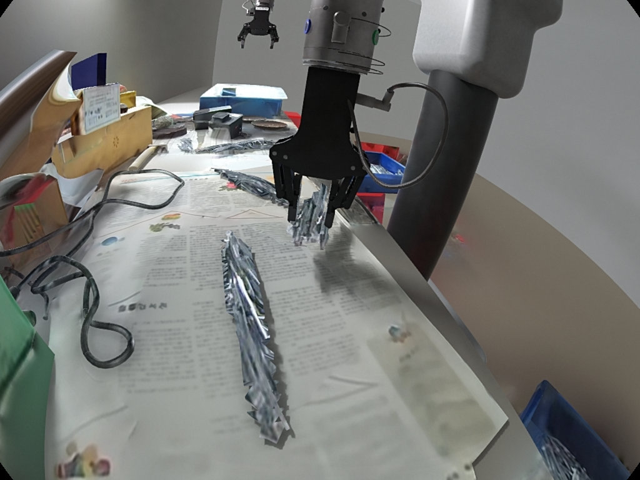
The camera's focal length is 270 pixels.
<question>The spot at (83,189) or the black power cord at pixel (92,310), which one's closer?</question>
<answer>the black power cord at pixel (92,310)</answer>
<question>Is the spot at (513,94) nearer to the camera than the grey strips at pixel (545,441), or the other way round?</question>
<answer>the grey strips at pixel (545,441)</answer>
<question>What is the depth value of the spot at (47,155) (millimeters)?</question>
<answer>196 mm</answer>
